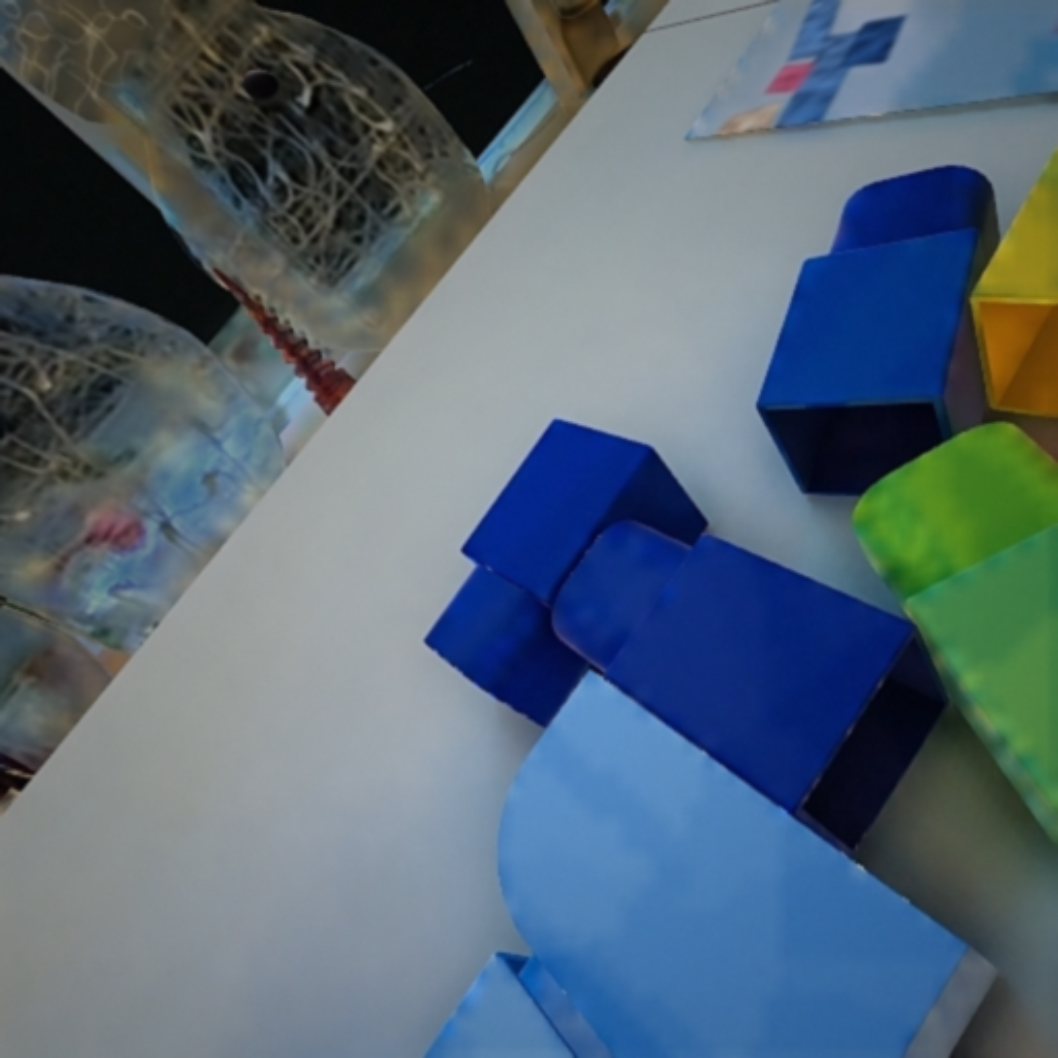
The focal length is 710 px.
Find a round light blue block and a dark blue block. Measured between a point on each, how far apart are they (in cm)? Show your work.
Round light blue block: at (829, 963), depth: about 8.2 cm
Dark blue block: at (870, 680), depth: about 9.6 cm
Offset across the image: about 3.2 cm
Depth offset = 9.6 - 8.2 = 1.4 cm
Distance = sqrt(offset across the image^2 + depth offset^2) = sqrt(3.2^2 + 1.4^2) = 3.5 cm
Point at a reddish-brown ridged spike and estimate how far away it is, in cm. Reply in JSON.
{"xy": [317, 368], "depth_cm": 98.7}
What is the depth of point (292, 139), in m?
0.934
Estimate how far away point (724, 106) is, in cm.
24.8
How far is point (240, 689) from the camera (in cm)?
23.2
